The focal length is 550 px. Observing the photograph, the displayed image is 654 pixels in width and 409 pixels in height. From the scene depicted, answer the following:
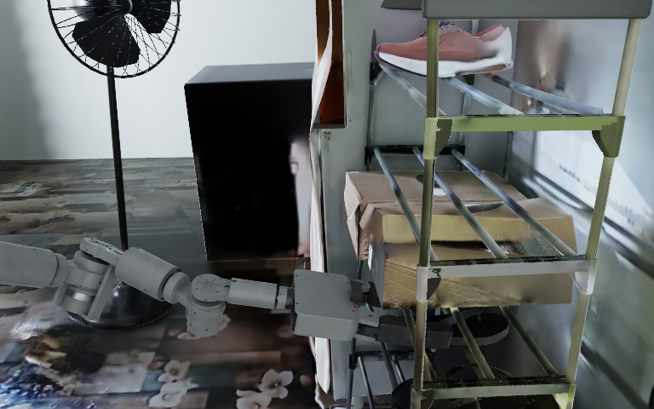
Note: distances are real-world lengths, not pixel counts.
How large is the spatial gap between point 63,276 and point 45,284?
34 mm

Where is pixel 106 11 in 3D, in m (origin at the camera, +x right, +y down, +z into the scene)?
(-0.679, -0.593, 1.688)

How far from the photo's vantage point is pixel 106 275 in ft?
3.621

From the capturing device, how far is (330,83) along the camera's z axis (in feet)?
3.763

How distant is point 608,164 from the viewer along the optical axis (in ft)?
1.955

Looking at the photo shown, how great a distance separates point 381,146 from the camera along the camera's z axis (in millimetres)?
1154

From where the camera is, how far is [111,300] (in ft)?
6.599

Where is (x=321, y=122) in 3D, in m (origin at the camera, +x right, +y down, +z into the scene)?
(-0.012, -0.176, 1.174)

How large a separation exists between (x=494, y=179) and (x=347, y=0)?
458 mm

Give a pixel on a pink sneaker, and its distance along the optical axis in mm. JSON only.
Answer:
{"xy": [462, 55], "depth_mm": 882}

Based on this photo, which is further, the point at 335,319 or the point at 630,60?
the point at 335,319

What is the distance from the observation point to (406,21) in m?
1.073

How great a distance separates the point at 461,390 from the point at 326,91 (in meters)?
0.682

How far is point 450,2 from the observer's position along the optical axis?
53.3 cm

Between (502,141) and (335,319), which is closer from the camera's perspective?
(335,319)

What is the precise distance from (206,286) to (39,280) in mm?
304

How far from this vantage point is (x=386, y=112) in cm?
113.7

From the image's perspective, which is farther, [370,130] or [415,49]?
[370,130]

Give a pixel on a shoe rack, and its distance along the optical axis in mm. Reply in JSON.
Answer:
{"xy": [428, 388], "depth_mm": 689}
